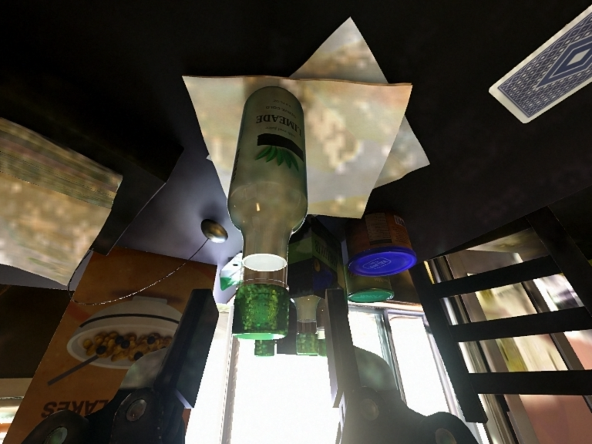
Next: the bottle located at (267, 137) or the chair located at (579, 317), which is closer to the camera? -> the bottle
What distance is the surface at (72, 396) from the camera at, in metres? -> 0.298 m
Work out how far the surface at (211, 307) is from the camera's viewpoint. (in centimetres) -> 10.6 cm
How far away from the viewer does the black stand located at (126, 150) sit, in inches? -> 7.6 in
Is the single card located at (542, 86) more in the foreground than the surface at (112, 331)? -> yes
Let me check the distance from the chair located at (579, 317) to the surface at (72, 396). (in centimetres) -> 97.8 cm
